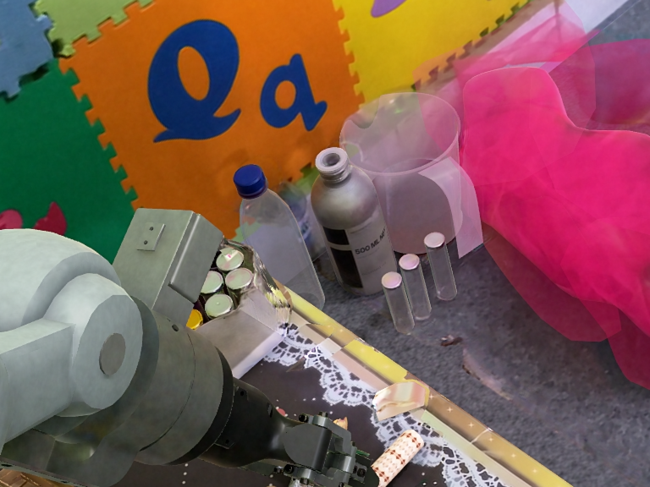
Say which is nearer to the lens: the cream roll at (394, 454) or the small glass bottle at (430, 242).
The cream roll
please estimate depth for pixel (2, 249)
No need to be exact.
18 inches
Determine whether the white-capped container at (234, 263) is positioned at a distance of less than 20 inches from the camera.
No
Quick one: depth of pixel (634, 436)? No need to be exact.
40 inches
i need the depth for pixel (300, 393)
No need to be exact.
33 inches
